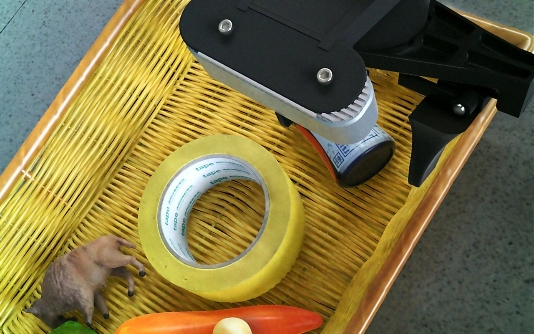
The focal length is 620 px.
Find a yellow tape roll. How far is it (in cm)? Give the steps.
Location: (288, 234)
Opposite edges: (148, 180), (298, 254)
Span in the image = √((298 − 148)² + (254 − 180)²) = 167 px
Actual span ≈ 11.6 cm
Distance = focal length × actual span / span in the image = 620 × 11.6 / 167 = 43.1 cm
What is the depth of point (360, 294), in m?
0.367
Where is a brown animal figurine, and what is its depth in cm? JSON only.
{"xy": [71, 274], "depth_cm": 44.8}
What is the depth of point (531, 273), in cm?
39.9
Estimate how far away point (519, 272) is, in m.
0.401
